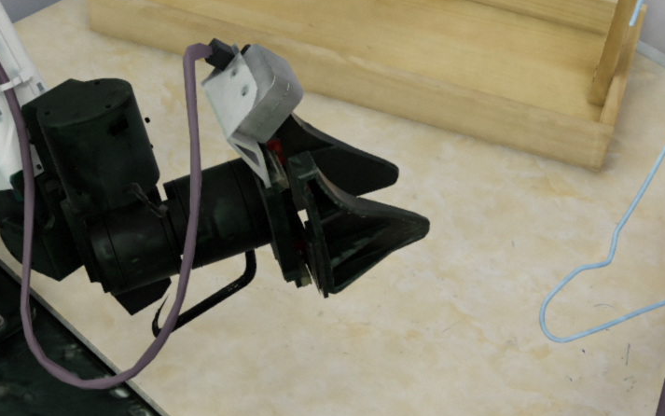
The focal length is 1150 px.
For this image, determine the depth of the blue hanger seen at column 658, row 304.
32.3 in
Let me know the depth of the spot at column 212, row 8.
51.2 in
Does the spot at column 304, row 368 lie farther from the camera than the spot at column 531, row 107? Write 1 for yes and 0 for no.
0
Is the spot at column 496, row 364 in excess of 20 in from the lens? Write 1 for yes and 0 for no.
1
How much distance lies between the spot at column 212, row 8 and the blue hanger seen at column 658, row 304, point to point?
26.5 in
Can you measure the spot at column 496, row 364 to the spot at column 617, row 81?
14.4 in
Less than 70 in from the camera: is that where the spot at column 475, row 260 is? Write 1 for yes and 0 for no.
1
